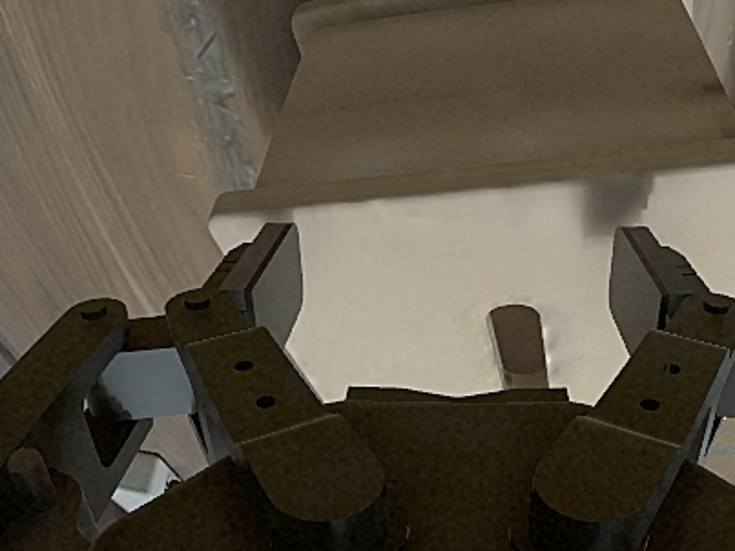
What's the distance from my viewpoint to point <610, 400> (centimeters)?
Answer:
7.6 cm.
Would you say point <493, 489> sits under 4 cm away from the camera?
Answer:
No.
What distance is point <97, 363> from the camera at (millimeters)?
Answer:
101 mm.
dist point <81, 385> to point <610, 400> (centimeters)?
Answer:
7.6 cm.
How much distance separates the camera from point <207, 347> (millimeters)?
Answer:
92 mm.
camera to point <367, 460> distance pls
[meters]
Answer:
0.066 m.
